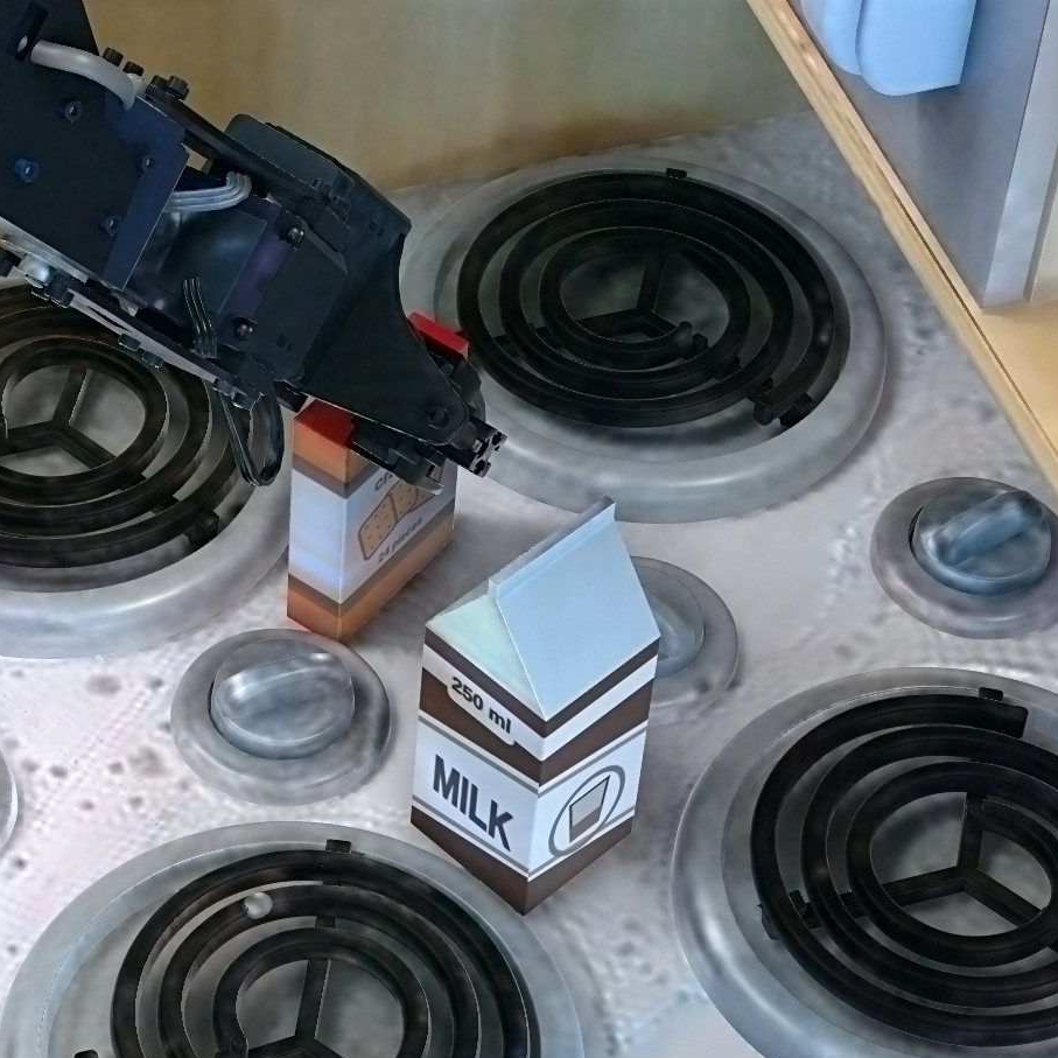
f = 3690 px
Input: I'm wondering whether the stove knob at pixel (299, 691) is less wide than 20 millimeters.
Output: No
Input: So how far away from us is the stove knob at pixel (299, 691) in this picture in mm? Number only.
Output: 904
